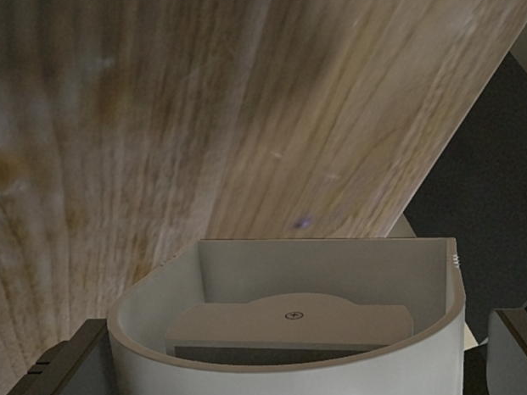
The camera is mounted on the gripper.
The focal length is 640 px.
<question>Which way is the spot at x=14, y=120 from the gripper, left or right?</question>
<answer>left</answer>
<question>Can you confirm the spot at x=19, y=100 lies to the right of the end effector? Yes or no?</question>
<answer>No.</answer>
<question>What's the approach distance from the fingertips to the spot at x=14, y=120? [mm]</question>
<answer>39</answer>
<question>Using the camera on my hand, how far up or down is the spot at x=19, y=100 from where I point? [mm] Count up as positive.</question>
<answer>+55</answer>
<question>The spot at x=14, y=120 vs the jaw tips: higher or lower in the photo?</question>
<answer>Higher.</answer>
